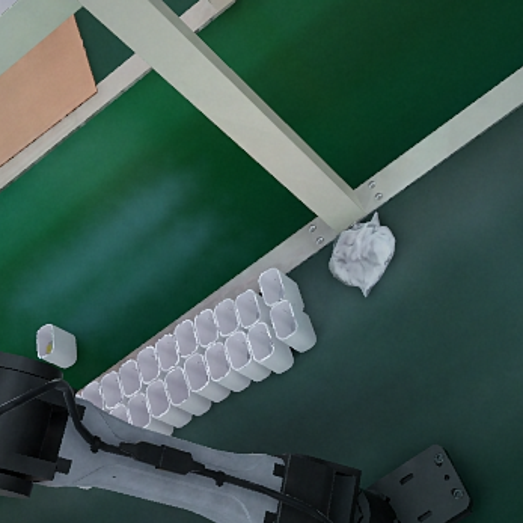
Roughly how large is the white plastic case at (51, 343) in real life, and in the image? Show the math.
Physical size ≈ 5.6 cm
Edges: (36, 336), (76, 356)
Size in pixels = sqrt((76 - 36)^2 + (356 - 336)^2) = 45 px
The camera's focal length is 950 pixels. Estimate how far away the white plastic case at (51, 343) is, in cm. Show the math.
Distance = focal length * physical size / size in pixels = 950 * 5.6 / 45 = 118.2 cm
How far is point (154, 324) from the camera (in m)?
1.165
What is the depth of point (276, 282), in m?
1.068
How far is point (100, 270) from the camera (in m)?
1.249
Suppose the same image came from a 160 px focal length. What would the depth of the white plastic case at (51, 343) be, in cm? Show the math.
Distance = focal length * physical size / size in pixels = 160 * 5.6 / 45 = 19.9 cm
